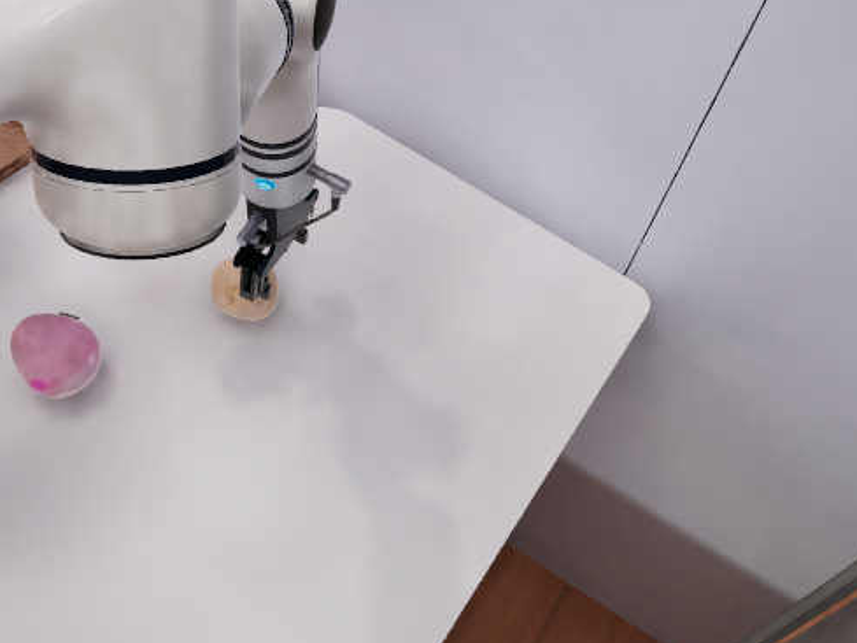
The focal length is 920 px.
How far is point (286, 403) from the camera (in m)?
0.803
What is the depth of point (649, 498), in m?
1.231
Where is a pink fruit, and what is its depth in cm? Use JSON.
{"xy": [42, 346], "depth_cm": 72.3}
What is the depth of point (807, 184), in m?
0.789
